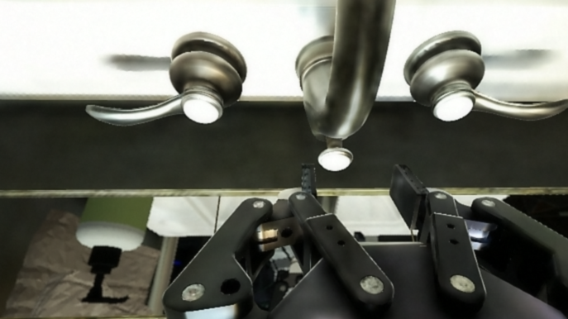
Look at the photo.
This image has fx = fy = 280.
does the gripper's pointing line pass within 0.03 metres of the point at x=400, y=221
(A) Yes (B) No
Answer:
B
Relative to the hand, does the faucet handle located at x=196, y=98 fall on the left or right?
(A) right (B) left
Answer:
B
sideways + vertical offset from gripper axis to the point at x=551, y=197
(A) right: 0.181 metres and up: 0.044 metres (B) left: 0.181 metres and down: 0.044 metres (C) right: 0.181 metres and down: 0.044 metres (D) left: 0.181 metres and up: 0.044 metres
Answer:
C
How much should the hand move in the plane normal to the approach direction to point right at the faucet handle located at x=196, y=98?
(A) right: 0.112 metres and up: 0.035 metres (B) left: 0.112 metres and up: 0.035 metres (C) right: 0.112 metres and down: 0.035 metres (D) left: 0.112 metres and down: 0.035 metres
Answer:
B
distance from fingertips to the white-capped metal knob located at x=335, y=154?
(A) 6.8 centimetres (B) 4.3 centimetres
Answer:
B
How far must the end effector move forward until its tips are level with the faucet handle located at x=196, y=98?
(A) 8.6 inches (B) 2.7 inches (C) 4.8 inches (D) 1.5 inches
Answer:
B
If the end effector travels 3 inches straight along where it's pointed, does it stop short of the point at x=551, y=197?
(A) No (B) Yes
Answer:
A
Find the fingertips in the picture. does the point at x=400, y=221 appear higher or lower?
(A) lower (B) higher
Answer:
A
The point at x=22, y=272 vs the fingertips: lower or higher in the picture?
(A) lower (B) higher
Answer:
A
